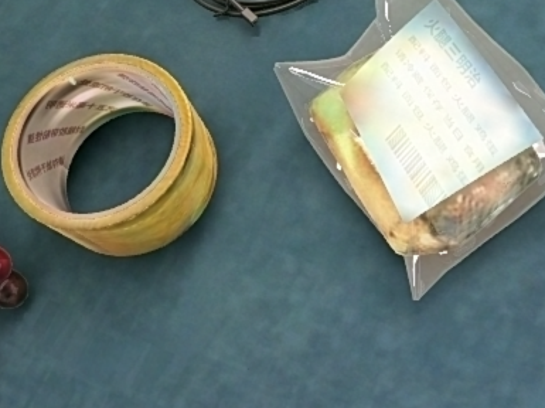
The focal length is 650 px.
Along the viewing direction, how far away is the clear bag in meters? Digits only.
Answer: 0.303
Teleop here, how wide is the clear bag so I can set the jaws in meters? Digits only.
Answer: 0.110
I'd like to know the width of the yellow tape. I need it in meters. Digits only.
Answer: 0.104
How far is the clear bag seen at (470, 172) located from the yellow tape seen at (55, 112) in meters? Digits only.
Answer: 0.213
